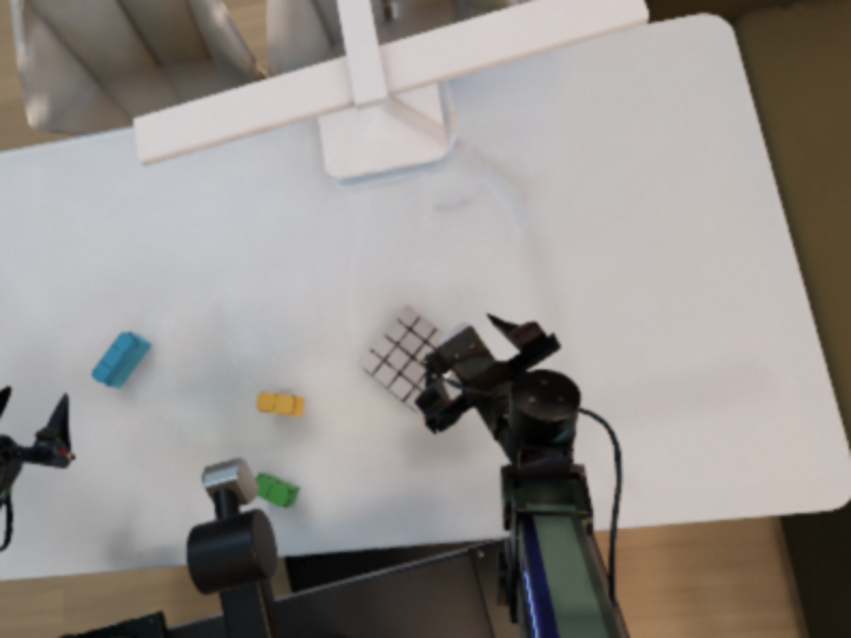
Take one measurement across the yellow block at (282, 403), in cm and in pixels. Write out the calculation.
True size ≈ 7.3 cm
Endpoints: (256, 401), (302, 406)
Size in pixels = √((302 - 256)² + (406 - 401)²) = 46 px
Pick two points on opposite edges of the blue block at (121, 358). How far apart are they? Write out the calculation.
True size ≈ 9.7 cm
Endpoints: (103, 383), (139, 335)
Size in pixels = √((139 - 103)² + (383 - 335)²) = 60 px
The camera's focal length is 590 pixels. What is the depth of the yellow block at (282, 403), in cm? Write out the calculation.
Depth = focal length × true size / size in pixels = 590 × 7.3 / 46 = 93.6 cm
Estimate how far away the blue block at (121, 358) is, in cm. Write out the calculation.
Depth = focal length × true size / size in pixels = 590 × 9.7 / 60 = 95.4 cm
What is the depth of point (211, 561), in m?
0.491
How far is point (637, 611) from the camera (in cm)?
149.2
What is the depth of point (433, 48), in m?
0.496
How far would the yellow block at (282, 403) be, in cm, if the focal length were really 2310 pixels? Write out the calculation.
Depth = focal length × true size / size in pixels = 2310 × 7.3 / 46 = 366.6 cm
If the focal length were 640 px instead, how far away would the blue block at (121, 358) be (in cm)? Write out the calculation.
Depth = focal length × true size / size in pixels = 640 × 9.7 / 60 = 103.5 cm
